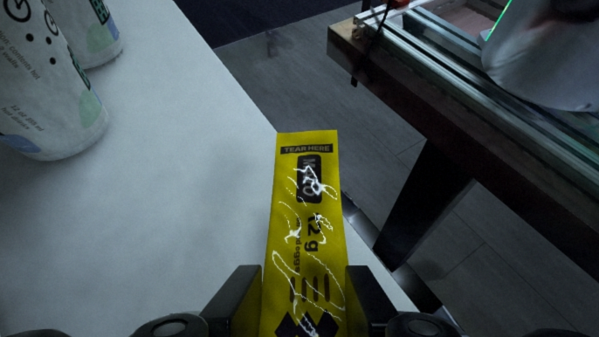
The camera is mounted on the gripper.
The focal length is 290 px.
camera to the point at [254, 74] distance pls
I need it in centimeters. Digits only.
160.5
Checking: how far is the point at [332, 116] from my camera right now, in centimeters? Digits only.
140.9
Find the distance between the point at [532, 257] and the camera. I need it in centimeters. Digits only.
99.4
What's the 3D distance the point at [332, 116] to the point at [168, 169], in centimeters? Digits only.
126.1
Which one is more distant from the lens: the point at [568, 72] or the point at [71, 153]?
point at [568, 72]
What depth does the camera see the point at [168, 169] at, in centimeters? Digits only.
20.1
